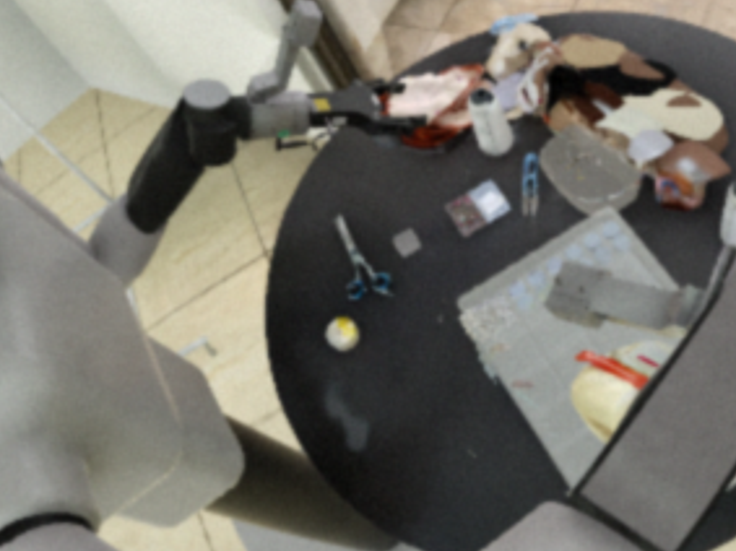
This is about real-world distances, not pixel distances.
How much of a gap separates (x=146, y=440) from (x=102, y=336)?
98 mm

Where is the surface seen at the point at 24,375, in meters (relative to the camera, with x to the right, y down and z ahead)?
(-0.247, 0.076, 0.459)

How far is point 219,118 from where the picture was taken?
790mm

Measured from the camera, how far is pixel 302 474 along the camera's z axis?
3.159 ft

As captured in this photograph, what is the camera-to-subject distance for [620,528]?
27.1 cm

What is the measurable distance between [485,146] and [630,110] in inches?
8.48

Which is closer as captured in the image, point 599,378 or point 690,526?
point 690,526

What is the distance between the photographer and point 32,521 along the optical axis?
42.9 cm

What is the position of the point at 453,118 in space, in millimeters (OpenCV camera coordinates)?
(128, -237, 1025)

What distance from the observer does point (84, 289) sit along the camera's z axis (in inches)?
24.07

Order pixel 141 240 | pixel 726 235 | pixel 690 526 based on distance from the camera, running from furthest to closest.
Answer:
pixel 141 240
pixel 726 235
pixel 690 526

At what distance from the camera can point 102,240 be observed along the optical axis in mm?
887

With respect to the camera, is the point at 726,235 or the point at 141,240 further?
the point at 141,240

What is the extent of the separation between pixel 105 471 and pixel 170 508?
193mm

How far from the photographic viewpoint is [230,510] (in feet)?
2.79

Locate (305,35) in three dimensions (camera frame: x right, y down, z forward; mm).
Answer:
(-74, -264, 741)

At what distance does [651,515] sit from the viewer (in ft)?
0.86

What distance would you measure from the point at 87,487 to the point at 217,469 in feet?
0.81

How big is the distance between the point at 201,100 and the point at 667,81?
0.64m

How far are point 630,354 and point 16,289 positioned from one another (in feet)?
1.77

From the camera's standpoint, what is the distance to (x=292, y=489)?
0.93 metres

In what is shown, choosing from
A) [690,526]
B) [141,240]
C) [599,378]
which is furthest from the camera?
[141,240]
